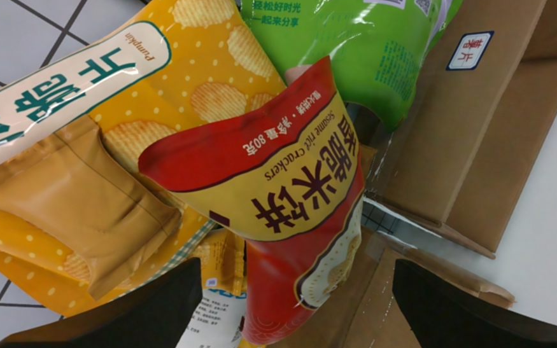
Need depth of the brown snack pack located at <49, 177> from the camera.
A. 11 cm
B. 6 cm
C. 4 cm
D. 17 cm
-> A.
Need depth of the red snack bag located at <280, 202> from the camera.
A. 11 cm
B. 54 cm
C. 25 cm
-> A.
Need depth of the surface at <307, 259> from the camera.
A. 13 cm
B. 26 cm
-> A.
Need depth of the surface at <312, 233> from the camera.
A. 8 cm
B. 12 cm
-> B.
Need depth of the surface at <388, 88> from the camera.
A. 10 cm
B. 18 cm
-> B.
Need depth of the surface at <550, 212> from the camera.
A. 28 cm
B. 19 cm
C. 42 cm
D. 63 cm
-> A.
